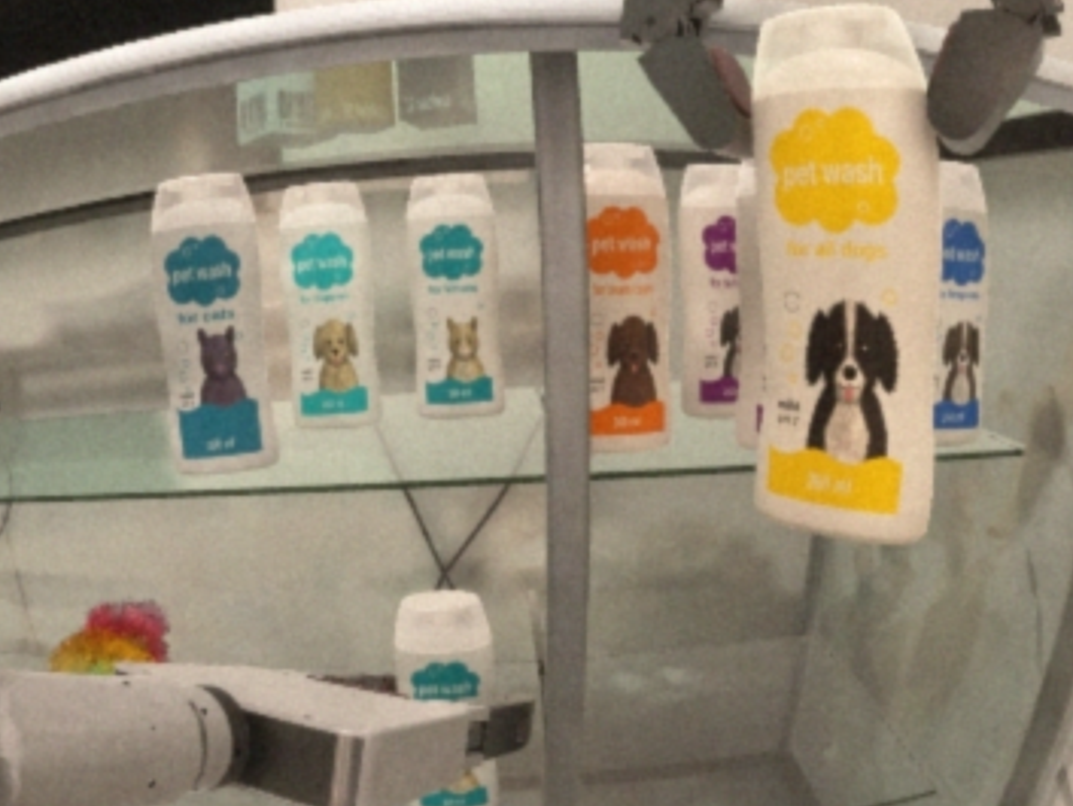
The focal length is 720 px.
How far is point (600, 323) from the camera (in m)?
0.438
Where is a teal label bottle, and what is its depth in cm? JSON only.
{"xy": [445, 333], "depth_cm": 57.5}
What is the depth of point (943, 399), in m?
0.415
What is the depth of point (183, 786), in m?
0.243
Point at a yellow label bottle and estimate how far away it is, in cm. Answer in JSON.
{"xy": [852, 393], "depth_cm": 22.9}
